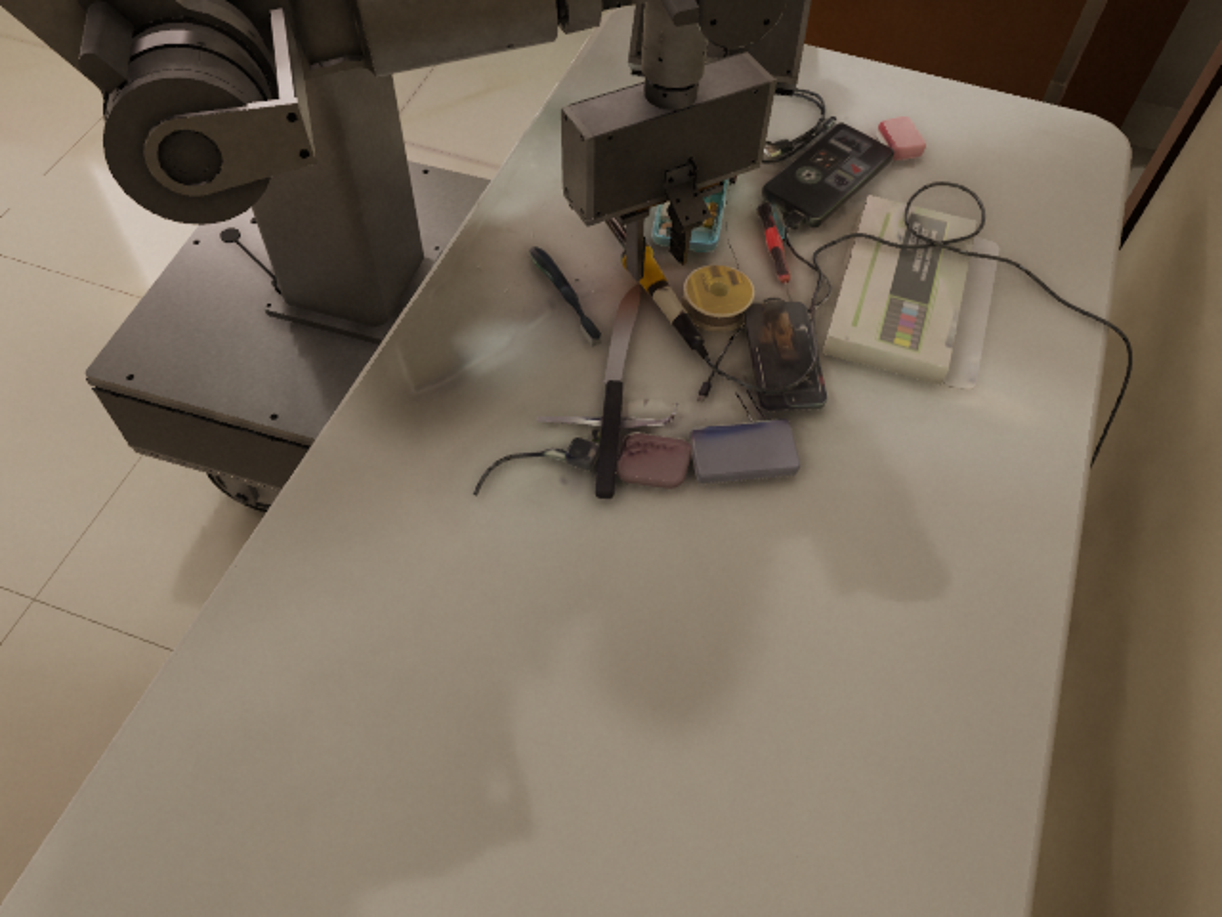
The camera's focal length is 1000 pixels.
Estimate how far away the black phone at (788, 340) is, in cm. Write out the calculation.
Physical size: about 5.8 cm
Endpoints: (748, 348), (811, 337)
Apparent size = sqrt((811 - 748)^2 + (348 - 337)^2) = 64 px
Distance from the camera = focal length * physical size / apparent size = 1000 * 5.8 / 64 = 90.6 cm
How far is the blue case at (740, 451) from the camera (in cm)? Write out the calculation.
Physical size: about 8.7 cm
Endpoints: (691, 456), (795, 446)
Apparent size = sqrt((795 - 691)^2 + (456 - 446)^2) = 104 px
Distance from the camera = focal length * physical size / apparent size = 1000 * 8.7 / 104 = 83.7 cm
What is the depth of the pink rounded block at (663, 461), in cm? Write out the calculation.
Physical size: about 5.7 cm
Endpoints: (618, 455), (688, 465)
Apparent size = sqrt((688 - 618)^2 + (465 - 455)^2) = 71 px
Distance from the camera = focal length * physical size / apparent size = 1000 * 5.7 / 71 = 80.3 cm
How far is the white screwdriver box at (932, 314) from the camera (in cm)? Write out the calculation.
Physical size: about 14.1 cm
Endpoints: (840, 292), (986, 327)
Apparent size = sqrt((986 - 840)^2 + (327 - 292)^2) = 150 px
Distance from the camera = focal length * physical size / apparent size = 1000 * 14.1 / 150 = 94.0 cm
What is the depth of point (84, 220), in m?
2.002
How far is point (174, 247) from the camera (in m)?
1.968
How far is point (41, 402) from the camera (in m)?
1.749
